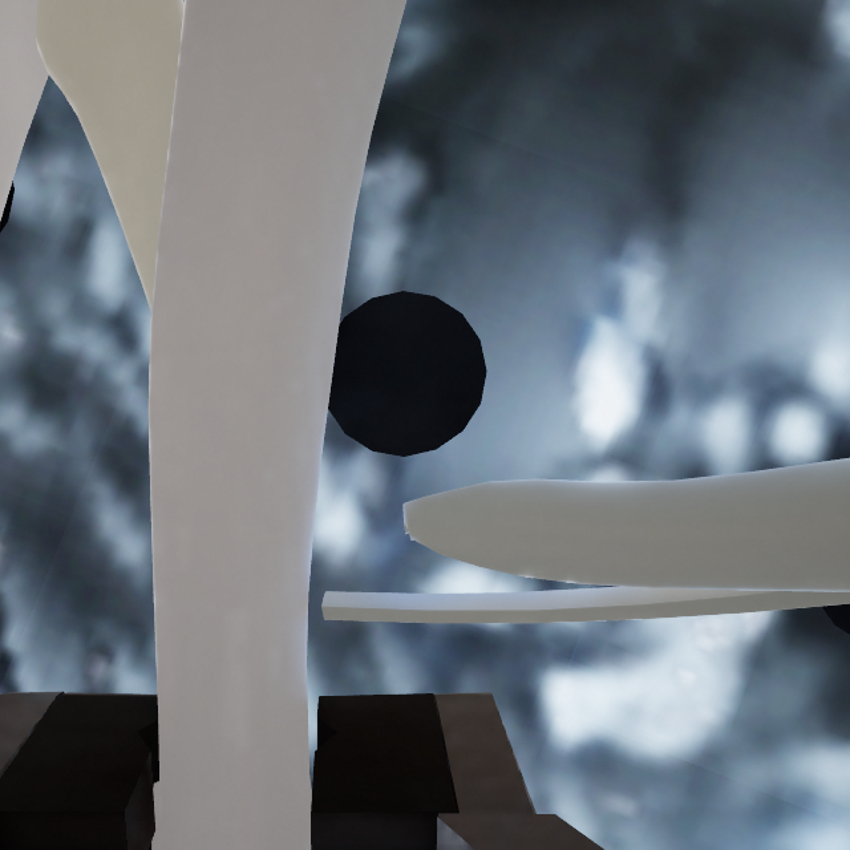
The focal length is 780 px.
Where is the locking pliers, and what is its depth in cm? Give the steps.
Location: (778, 546)
Edges: (671, 481), (683, 617)
Apparent size = √((683 - 671)² + (617 - 481)²) = 137 px
Physical size ≈ 1.1 cm
Distance from the camera = focal length · physical size / apparent size = 780 · 1.1 / 137 = 6.3 cm
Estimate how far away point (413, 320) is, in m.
0.13
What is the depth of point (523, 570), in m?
0.06
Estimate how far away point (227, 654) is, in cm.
5.7
